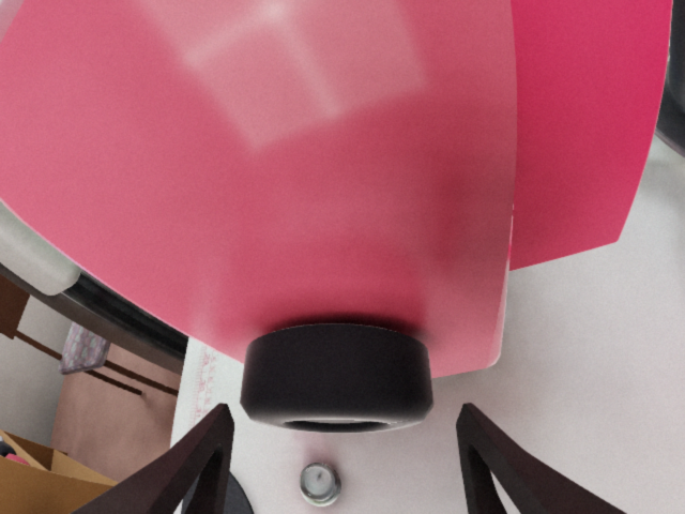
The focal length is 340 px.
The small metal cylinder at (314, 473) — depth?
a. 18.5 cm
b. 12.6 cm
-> a. 18.5 cm
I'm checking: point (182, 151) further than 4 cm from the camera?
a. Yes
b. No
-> a. Yes
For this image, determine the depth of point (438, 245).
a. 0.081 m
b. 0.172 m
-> a. 0.081 m
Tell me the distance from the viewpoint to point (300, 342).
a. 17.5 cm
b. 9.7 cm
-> b. 9.7 cm
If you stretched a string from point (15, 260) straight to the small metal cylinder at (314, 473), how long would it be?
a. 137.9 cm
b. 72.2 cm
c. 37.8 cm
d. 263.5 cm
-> c. 37.8 cm
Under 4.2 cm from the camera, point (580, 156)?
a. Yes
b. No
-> b. No
